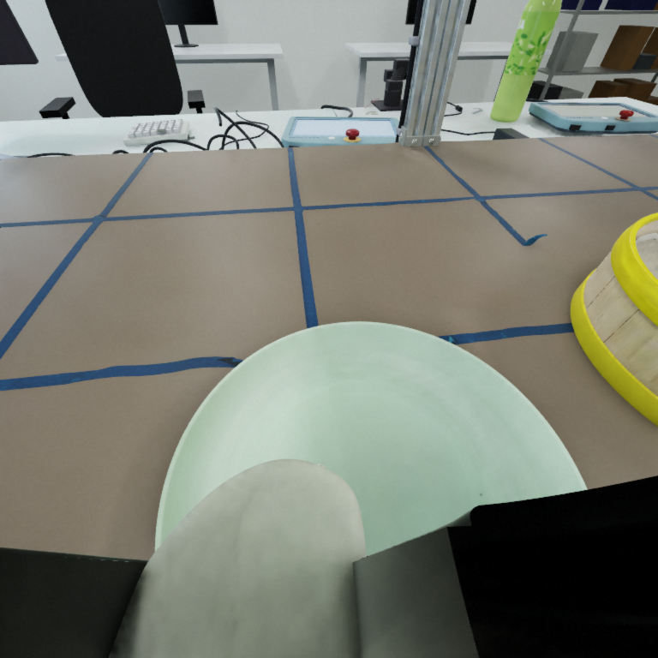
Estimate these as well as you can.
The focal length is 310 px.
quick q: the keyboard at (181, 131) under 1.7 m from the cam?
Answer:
yes
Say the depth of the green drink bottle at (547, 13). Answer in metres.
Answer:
0.796
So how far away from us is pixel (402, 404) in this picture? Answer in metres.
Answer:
0.200
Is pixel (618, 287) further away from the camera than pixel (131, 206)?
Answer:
no
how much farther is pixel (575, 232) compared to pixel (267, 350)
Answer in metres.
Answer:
0.159
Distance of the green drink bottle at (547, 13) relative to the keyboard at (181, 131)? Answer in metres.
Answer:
1.000
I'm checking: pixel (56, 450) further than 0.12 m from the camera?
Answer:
yes
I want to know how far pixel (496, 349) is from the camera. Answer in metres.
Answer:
0.239
